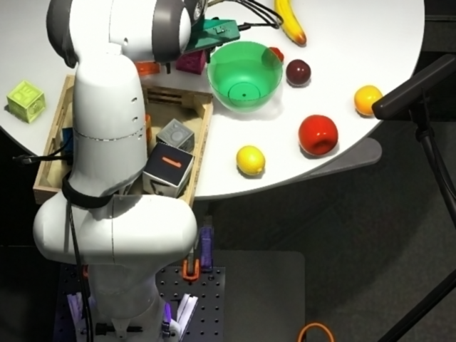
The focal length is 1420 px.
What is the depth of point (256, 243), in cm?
357.8
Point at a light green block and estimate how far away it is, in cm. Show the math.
Location: (25, 92)
Endpoints: (14, 88), (38, 114)
Size in the image = sqrt((38 - 14)**2 + (114 - 88)**2) = 35 px
Actual size ~ 7.3 cm
Depth = focal length * actual size / size in the image = 1420 * 7.3 / 35 = 296.2 cm
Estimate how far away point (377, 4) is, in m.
3.049
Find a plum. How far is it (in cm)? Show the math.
Location: (299, 68)
Endpoints: (288, 63), (307, 81)
Size in the image = sqrt((307 - 288)**2 + (81 - 63)**2) = 26 px
Actual size ~ 5.3 cm
Depth = focal length * actual size / size in the image = 1420 * 5.3 / 26 = 289.5 cm
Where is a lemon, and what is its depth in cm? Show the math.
Location: (245, 157)
Endpoints: (244, 146), (257, 173)
Size in the image = sqrt((257 - 244)**2 + (173 - 146)**2) = 30 px
Actual size ~ 5.9 cm
Depth = focal length * actual size / size in the image = 1420 * 5.9 / 30 = 279.3 cm
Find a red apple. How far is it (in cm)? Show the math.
Location: (314, 127)
Endpoints: (297, 135), (338, 135)
Size in the image = 338 - 297 = 41 px
Actual size ~ 8.0 cm
Depth = focal length * actual size / size in the image = 1420 * 8.0 / 41 = 277.1 cm
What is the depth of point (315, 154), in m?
2.804
